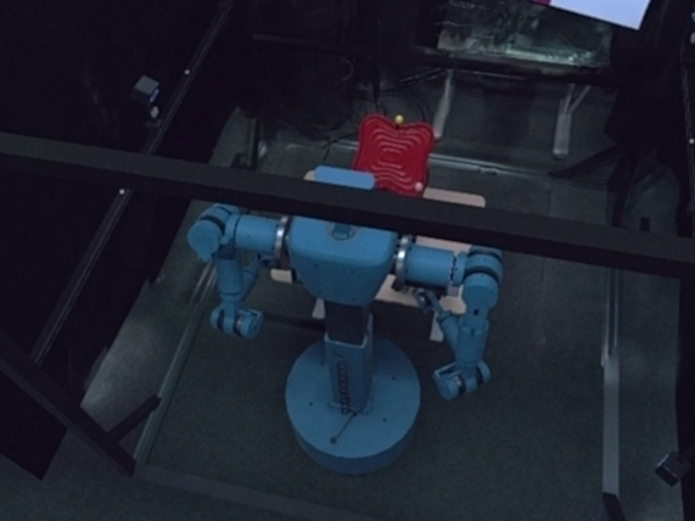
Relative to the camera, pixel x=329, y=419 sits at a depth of 260 cm.
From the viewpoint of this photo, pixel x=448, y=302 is 252 cm away.
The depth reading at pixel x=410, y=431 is 264 cm.
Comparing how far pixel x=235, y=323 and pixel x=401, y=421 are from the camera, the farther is pixel x=401, y=421.
